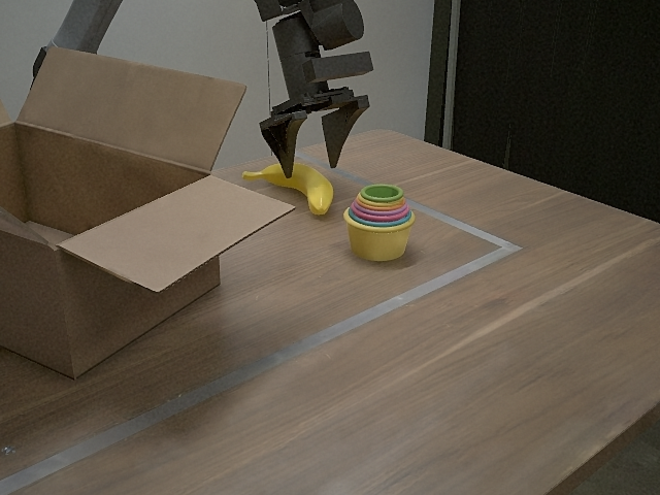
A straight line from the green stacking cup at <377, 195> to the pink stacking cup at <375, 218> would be 0.052 m long.
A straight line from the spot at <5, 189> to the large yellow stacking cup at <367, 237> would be 0.449 m long.
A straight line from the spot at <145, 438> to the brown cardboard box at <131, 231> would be 0.176 m long.
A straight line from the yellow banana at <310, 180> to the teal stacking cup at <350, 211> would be 0.165 m long.
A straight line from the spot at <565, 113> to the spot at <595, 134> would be 0.124 m long.
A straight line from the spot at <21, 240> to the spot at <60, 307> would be 0.065 m long.
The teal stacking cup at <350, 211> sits 0.897 m from the camera.
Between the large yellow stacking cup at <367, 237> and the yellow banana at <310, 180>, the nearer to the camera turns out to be the large yellow stacking cup.
